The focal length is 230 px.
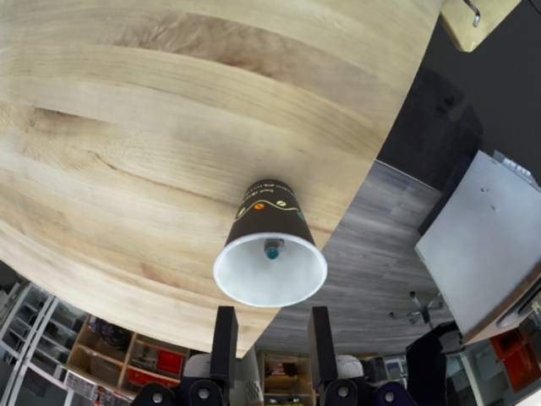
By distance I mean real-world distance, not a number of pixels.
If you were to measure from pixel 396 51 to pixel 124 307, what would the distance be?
62.9 centimetres

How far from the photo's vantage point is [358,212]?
134.6cm

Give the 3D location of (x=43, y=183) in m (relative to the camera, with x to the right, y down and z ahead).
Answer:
(-0.356, -0.030, 0.243)

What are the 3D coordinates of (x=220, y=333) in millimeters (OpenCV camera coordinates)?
(-22, 57, 90)

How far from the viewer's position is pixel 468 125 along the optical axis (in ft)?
3.329

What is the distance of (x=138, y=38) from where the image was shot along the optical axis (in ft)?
0.532

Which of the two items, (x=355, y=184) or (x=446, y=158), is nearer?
(x=355, y=184)

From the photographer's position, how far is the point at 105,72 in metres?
0.176

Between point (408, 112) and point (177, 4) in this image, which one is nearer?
point (177, 4)

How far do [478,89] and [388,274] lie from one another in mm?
1524

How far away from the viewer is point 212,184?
0.828 feet

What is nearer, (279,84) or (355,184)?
(279,84)

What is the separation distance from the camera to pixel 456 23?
0.227 metres

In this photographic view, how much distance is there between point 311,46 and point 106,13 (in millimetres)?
214

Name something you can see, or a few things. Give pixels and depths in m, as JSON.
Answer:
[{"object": "brown cup", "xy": [232, 275], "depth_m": 0.201}]

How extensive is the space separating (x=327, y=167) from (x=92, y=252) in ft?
1.299

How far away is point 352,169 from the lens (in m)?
0.243

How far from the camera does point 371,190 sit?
4.147 ft
